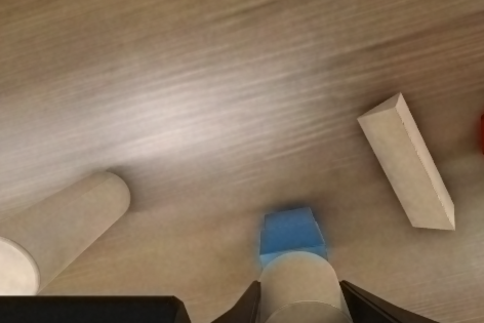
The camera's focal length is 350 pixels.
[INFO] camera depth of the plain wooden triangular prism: 18.5 cm
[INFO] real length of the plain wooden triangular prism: 7.8 cm
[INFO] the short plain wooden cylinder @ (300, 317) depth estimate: 10.2 cm
